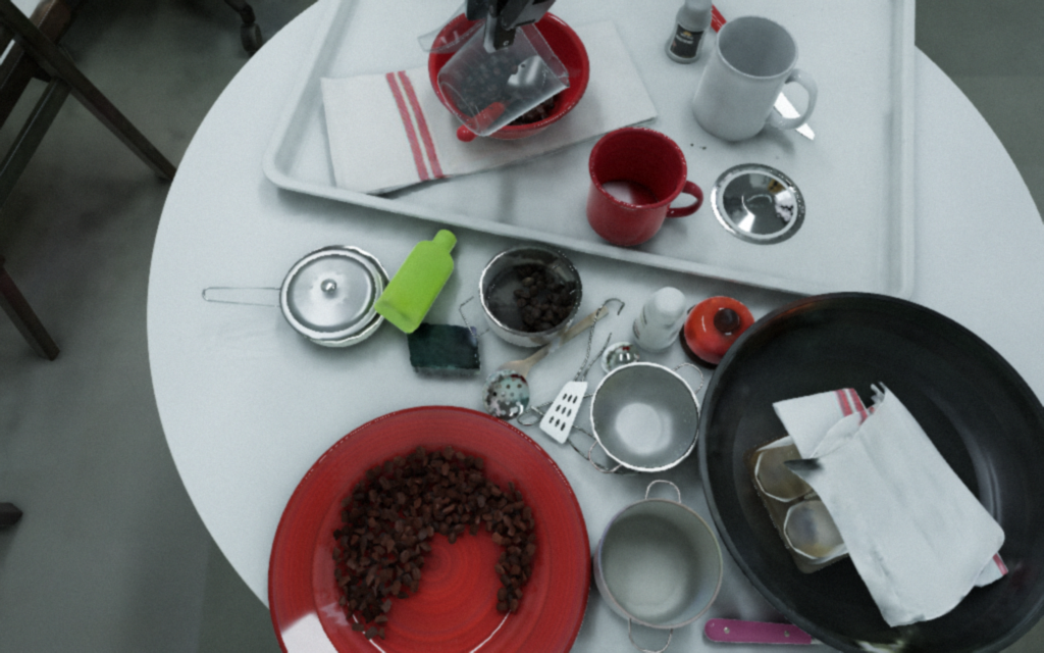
The depth at the chair at (41, 58) is 1170 mm.
The true width of the white mug at (757, 71) is 116 mm.
In this image, the depth of the white mug at (757, 71) is roughly 800 mm.
